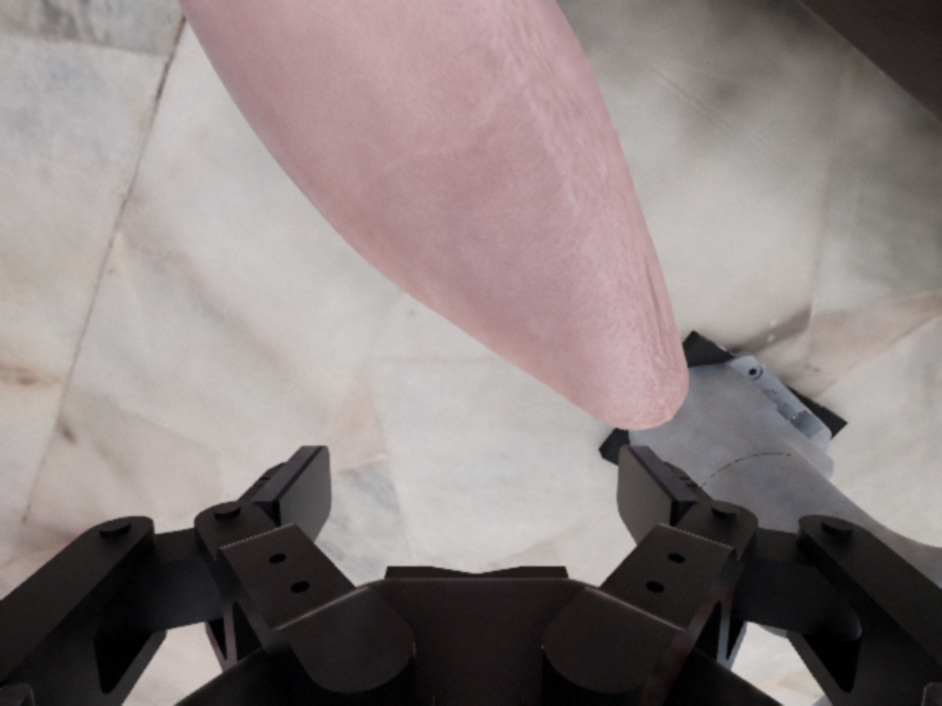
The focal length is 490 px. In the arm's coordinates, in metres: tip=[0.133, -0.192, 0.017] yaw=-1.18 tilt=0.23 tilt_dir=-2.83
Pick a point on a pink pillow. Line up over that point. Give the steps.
Pink pillow: pixel (517, 113)
Where the gripper would land: (477, 339)
Offset right in the image: about 0.014 m
Offset up in the image: about 0.101 m
Image right, in the arm's axes = (cos(yaw), sin(yaw)) = (cos(-1.18), sin(-1.18)) = (0.381, -0.925)
Image up, in the arm's axes = (-sin(yaw), cos(yaw)) = (0.925, 0.381)
Move = offset right * image right + offset up * image up = 0.014 * (0.381, -0.925) + 0.101 * (0.925, 0.381) = (0.099, 0.026) m
Goal = tip + move = (0.133, -0.192) + (0.099, 0.026) = (0.232, -0.166) m
Length of the move = sqrt(0.099^2 + 0.026^2) = 0.102 m
Lined up before the move (within 0.02 m)? 0.102 >= 0.02, so no
